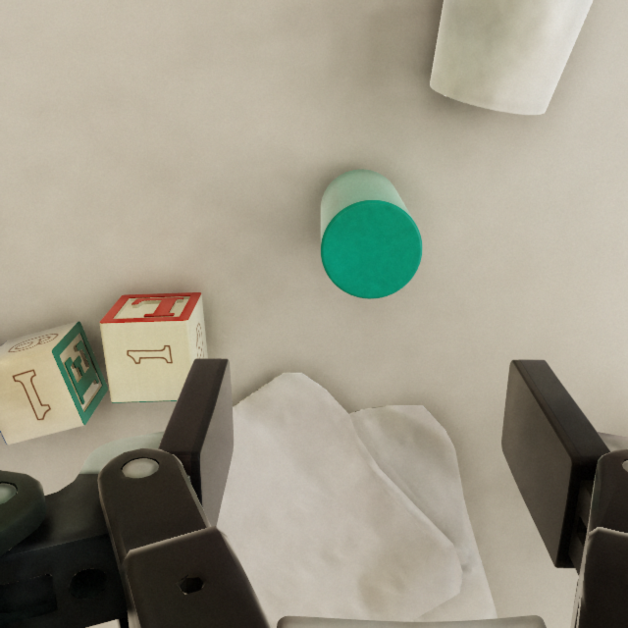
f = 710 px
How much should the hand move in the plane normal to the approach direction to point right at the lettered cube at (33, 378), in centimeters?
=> 10.7 cm left, 3.7 cm down
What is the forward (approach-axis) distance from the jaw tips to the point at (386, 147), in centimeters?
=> About 11.5 cm
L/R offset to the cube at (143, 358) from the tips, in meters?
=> 0.068 m left
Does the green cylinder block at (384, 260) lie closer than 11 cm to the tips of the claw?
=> Yep
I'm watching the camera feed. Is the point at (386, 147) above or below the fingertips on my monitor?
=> Above
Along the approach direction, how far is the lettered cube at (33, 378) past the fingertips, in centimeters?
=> About 8.4 cm
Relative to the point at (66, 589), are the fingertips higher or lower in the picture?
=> Higher
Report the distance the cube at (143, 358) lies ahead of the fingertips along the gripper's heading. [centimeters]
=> About 8.4 cm
